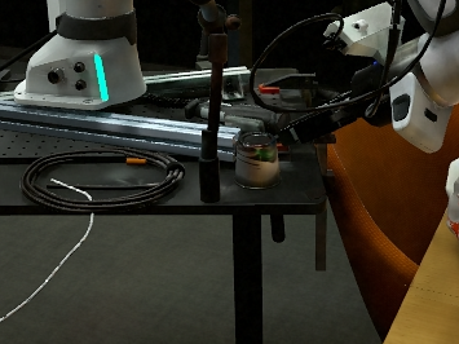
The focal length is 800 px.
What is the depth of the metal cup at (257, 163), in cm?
117.9
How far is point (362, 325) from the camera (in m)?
2.08
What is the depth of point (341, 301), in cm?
218.8
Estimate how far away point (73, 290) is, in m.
2.31
